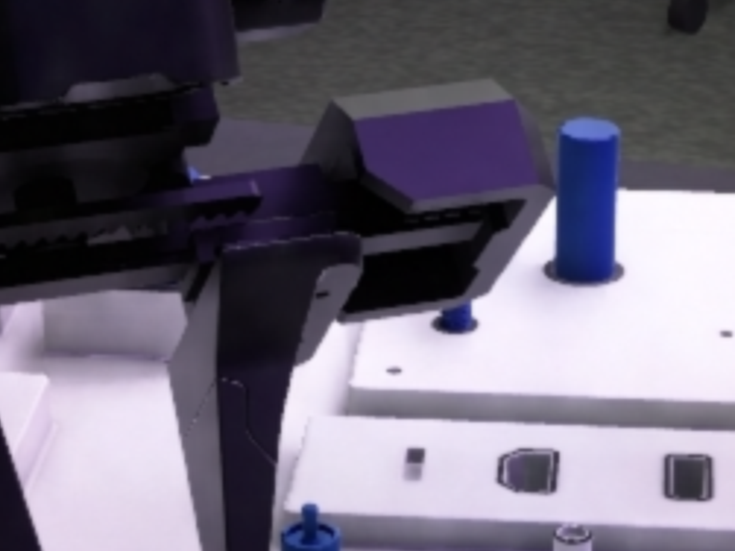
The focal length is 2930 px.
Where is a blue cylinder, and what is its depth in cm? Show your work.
Location: (581, 168)
Opposite edges: (584, 283), (588, 117)
Apparent span = √((588 - 584)² + (283 - 117)²) = 166 px
Actual span ≈ 4.4 cm
Distance from the camera = focal length · actual span / apparent span = 2930 · 4.4 / 166 = 77.7 cm
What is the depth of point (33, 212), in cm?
54.9
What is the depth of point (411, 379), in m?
0.73
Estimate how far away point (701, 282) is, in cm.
78.0
